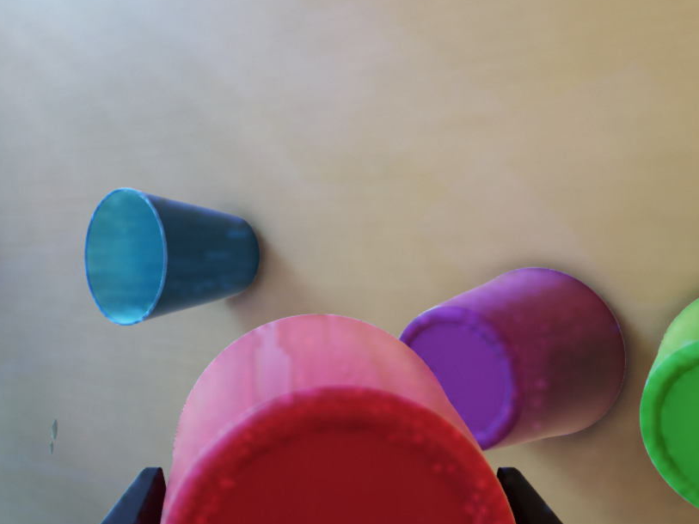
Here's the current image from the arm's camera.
Is the blue plastic cup seen at column 208, row 265 nearer to the camera than the spot at column 411, row 495, or the other way round? Answer in a sentence.
=> The nearer to the camera, of the spot at column 411, row 495 and the blue plastic cup seen at column 208, row 265, is the spot at column 411, row 495.
Which has the larger depth value, the spot at column 329, row 319 or the spot at column 535, row 365? Answer in a sentence.
=> Of the spot at column 329, row 319 and the spot at column 535, row 365, the more distant from the viewpoint is the spot at column 535, row 365.
Is the distance from the camera to the spot at column 420, row 416 smaller than the distance from the camera to the spot at column 205, row 376?
=> Yes
How much distance separates the camera from the spot at column 209, row 439? Answer in a sentence.
=> The camera is separated from the spot at column 209, row 439 by 3.8 inches.
How far away from the viewer does the spot at column 462, row 411 sit? Answer in a sentence.
=> From where the picture was taken, the spot at column 462, row 411 is about 9.2 inches away.
